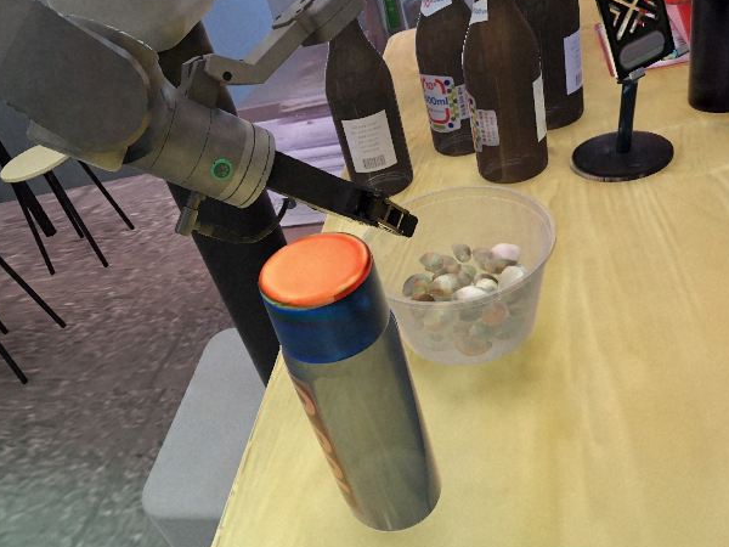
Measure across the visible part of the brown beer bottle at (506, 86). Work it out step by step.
True size ≈ 7.4 cm
Endpoints: (465, 90), (541, 83)
Apparent size = √((541 - 465)² + (90 - 83)²) = 76 px
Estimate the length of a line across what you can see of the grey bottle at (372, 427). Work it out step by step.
True size ≈ 6.5 cm
Endpoints: (320, 447), (422, 409)
Apparent size = √((422 - 320)² + (447 - 409)²) = 109 px
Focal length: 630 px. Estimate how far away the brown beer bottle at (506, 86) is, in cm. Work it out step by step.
Depth = focal length · true size / apparent size = 630 · 7.4 / 76 = 61.3 cm
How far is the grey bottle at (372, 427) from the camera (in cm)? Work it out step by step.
Depth = focal length · true size / apparent size = 630 · 6.5 / 109 = 37.6 cm
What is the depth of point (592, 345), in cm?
48.3
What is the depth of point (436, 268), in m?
0.496
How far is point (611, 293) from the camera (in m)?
0.520
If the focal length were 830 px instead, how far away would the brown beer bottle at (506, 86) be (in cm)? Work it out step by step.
Depth = focal length · true size / apparent size = 830 · 7.4 / 76 = 80.8 cm
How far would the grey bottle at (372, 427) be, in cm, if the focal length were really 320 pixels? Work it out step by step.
Depth = focal length · true size / apparent size = 320 · 6.5 / 109 = 19.1 cm
